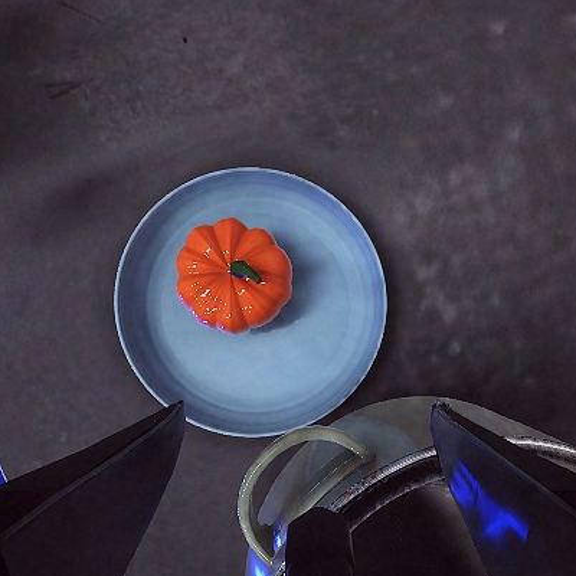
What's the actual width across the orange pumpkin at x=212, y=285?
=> 7.4 cm.
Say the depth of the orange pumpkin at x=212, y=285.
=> 23.1 cm.
